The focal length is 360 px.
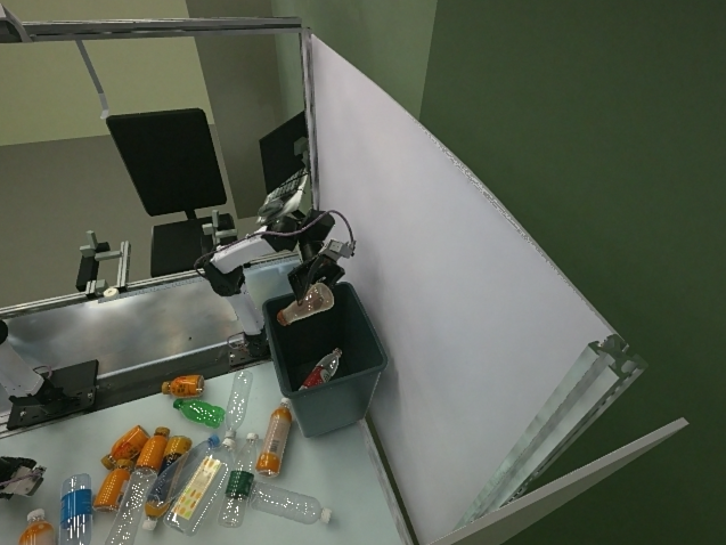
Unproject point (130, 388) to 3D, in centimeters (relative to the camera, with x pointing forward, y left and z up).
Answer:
(120.3, 77.2, -38.2)

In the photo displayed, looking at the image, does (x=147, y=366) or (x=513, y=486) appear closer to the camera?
(x=513, y=486)

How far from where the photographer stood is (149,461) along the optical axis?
3.252 ft

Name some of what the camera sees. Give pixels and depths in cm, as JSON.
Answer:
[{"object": "blue plastic bottle", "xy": [78, 526], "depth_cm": 88.6}, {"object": "clear plastic bottle", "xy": [321, 297], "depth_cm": 83.3}, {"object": "green plastic bottle", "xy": [215, 416], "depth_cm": 109.4}]

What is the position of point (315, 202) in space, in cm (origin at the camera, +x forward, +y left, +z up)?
(127.9, 17.1, 24.7)

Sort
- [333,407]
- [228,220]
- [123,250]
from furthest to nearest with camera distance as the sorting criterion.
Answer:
[228,220] > [123,250] > [333,407]

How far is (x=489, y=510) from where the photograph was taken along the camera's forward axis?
0.492m

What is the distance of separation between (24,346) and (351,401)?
1.218m

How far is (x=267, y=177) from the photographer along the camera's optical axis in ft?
3.762

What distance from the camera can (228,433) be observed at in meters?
1.072

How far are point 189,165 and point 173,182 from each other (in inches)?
5.65

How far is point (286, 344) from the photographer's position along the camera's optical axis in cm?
119.9

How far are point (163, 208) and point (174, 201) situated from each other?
81mm

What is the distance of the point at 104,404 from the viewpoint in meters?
1.161

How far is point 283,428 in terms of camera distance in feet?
3.539

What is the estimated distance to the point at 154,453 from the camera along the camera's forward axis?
3.309 ft

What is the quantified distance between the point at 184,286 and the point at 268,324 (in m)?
0.747

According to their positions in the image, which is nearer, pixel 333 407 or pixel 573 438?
pixel 573 438
